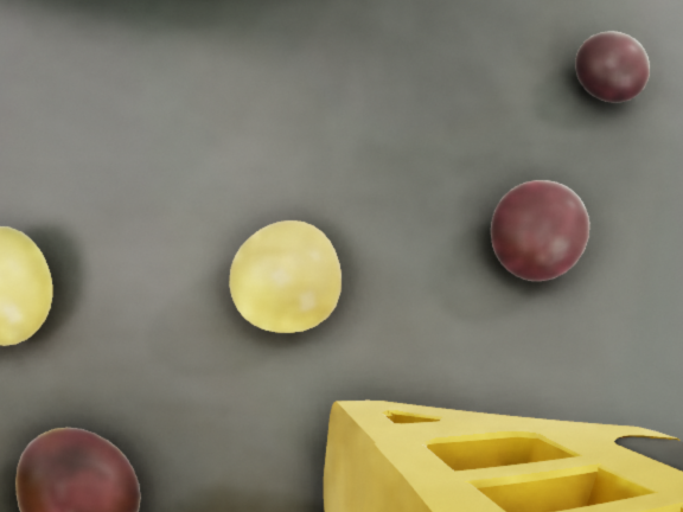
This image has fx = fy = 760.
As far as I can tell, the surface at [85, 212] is 0.10 meters from the camera.
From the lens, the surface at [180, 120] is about 0.11 meters away.
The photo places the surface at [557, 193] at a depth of 0.10 meters.
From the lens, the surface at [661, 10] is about 0.15 meters away.
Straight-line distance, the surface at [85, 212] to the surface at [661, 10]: 0.13 meters.
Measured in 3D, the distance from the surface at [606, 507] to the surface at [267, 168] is 0.08 meters.
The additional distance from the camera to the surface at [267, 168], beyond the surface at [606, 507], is 0.07 meters.
